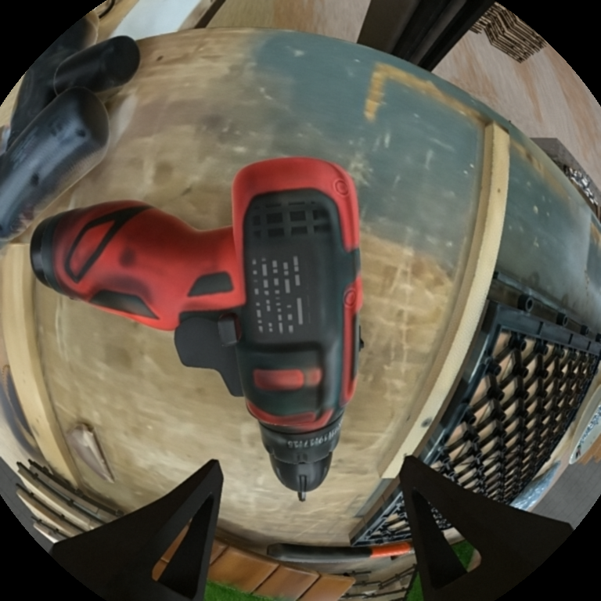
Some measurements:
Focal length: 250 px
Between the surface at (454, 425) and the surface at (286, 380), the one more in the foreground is the surface at (286, 380).
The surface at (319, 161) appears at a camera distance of 3 inches.
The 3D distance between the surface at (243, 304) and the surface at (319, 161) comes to 3 inches.
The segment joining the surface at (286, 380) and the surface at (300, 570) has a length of 13 inches.
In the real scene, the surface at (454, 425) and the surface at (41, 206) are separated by 14 inches, point to point.
